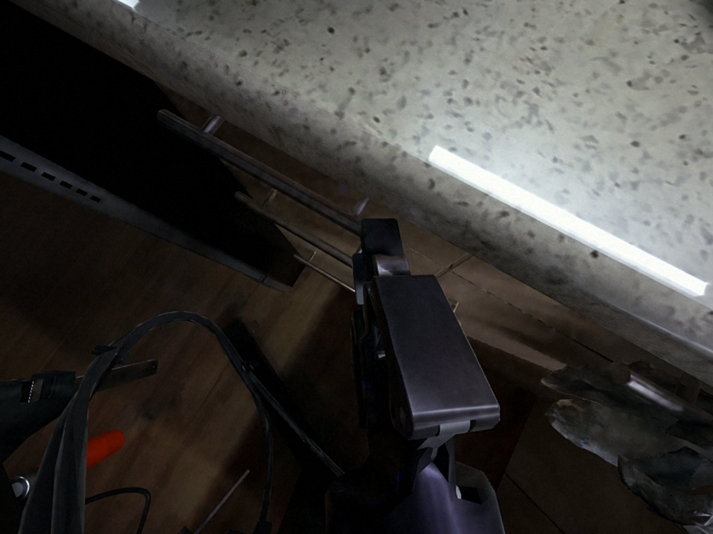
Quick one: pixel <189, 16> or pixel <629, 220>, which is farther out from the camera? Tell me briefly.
It's pixel <189, 16>.
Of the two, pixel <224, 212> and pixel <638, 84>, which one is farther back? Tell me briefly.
Pixel <224, 212> is further away.
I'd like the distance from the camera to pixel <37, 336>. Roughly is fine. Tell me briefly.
Looks like 93 cm.
